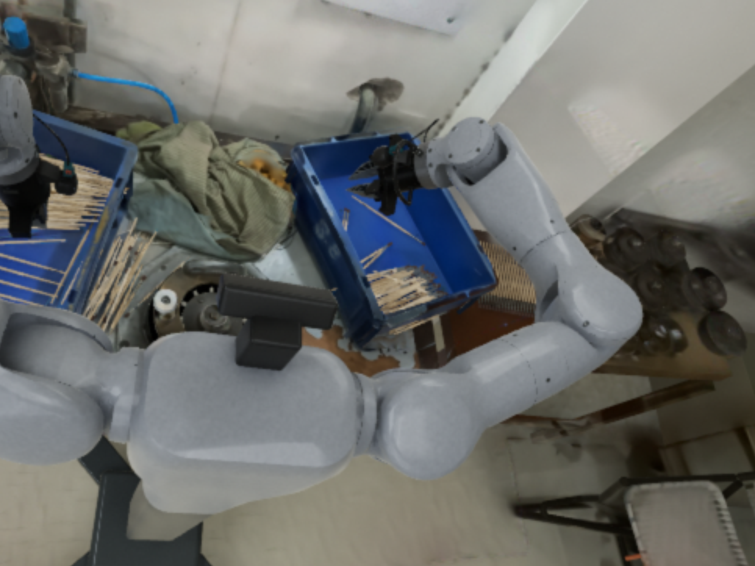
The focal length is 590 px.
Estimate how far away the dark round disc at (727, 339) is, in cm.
151.4
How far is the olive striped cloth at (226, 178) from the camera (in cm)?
120.7
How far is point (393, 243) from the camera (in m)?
1.316
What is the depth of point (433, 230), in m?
1.318
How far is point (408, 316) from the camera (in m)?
1.098
